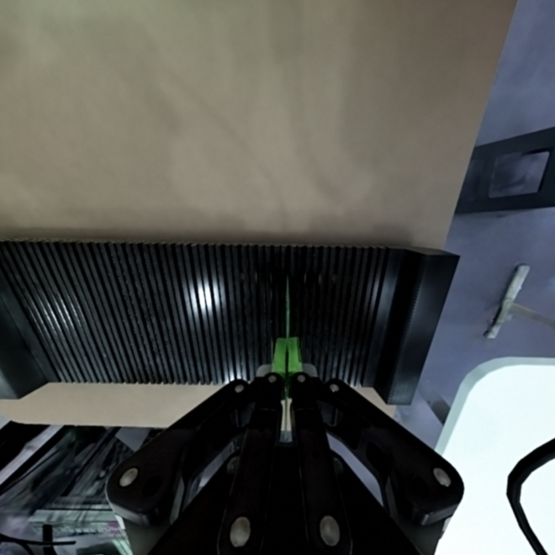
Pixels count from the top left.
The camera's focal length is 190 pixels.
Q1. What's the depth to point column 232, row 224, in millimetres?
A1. 206

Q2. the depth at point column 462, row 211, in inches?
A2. 37.8

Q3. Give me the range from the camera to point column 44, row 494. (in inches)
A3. 36.6

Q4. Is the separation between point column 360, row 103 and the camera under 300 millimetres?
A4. yep

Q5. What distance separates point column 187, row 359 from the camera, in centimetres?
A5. 23.7

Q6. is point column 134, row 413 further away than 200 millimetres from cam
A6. yep

